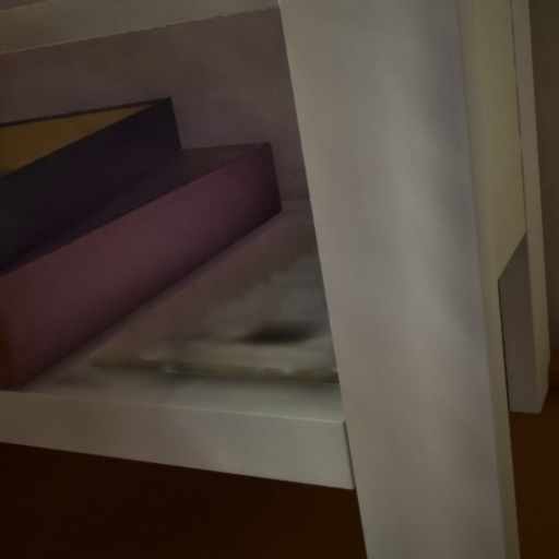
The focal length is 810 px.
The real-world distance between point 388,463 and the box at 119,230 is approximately 21.2 cm.
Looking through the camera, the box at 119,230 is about 43.3 cm away.
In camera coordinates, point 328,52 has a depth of 24.2 cm.
